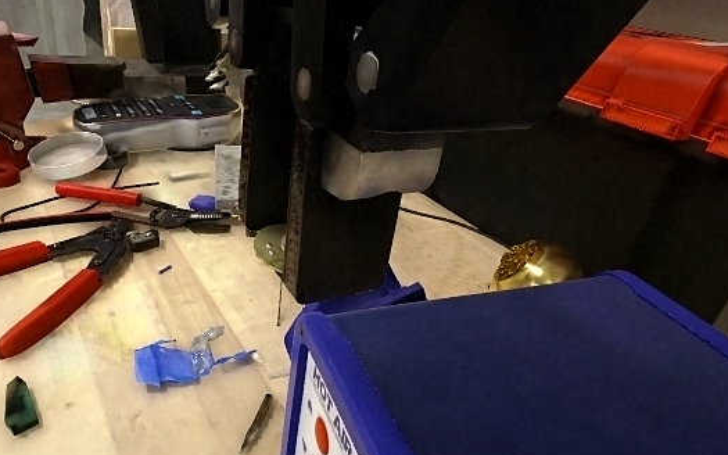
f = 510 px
[request] Find which of the crumpled blue scrap at pixel 201,364 and the handheld electronic gadget at pixel 176,119 lies farther from the camera.
[reply] In this photo, of the crumpled blue scrap at pixel 201,364 and the handheld electronic gadget at pixel 176,119, the more distant one is the handheld electronic gadget.
[request] Who's farther from the camera here, the red-handled pliers at pixel 78,294 or pixel 343,52?
[reply] Seen from the camera, of the red-handled pliers at pixel 78,294 and pixel 343,52 the further one is the red-handled pliers at pixel 78,294.
[request] How much more distant from the viewpoint is pixel 99,64 than pixel 29,304, in millimeters?
[reply] From the camera, pixel 99,64 is more distant than pixel 29,304 by 239 millimetres.
[request] Compared with pixel 391,423, is pixel 53,154 farther from the camera? Yes or no?
[reply] yes
[request] what depth is pixel 434,389 at
(in millimeters)
[reply] The distance between the lens and pixel 434,389 is 149 millimetres.
